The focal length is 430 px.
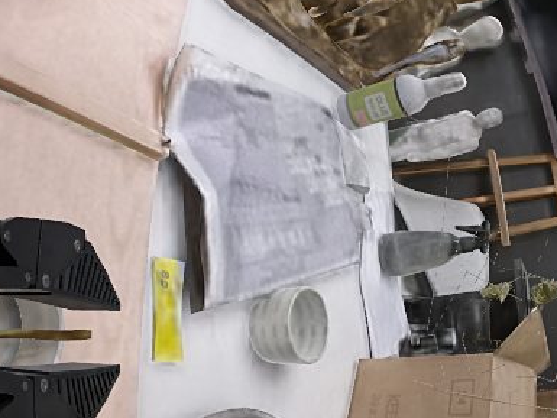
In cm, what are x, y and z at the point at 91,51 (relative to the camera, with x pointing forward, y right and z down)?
(34.0, -16.2, -14.2)

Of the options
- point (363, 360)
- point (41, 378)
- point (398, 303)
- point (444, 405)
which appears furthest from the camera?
point (398, 303)

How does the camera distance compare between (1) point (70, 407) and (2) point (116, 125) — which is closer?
(1) point (70, 407)

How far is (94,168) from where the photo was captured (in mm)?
325

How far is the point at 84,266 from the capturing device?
0.16 metres

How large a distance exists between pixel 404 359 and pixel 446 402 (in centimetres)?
10.0

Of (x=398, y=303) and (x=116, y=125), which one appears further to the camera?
(x=398, y=303)

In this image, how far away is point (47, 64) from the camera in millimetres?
300

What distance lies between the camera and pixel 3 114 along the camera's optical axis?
26.4 cm

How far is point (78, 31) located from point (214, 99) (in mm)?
169

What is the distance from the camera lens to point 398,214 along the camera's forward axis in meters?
1.48

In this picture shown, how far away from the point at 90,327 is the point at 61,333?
0.10m

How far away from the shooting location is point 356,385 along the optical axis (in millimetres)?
611

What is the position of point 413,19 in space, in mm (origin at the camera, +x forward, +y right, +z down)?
(666, 226, -326)

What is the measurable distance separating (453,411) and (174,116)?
0.50 metres

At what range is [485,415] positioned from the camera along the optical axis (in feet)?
1.55

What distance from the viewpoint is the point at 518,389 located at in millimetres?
506
